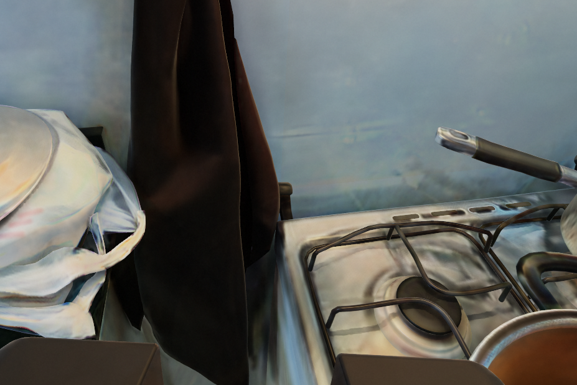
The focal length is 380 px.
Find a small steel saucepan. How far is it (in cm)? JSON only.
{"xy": [544, 167], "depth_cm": 38.1}
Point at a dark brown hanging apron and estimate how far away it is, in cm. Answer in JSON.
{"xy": [191, 115], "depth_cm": 40.4}
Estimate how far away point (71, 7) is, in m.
0.377
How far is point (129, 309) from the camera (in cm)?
61.4
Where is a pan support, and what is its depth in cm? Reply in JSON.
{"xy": [467, 352], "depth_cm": 34.0}
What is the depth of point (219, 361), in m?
0.541
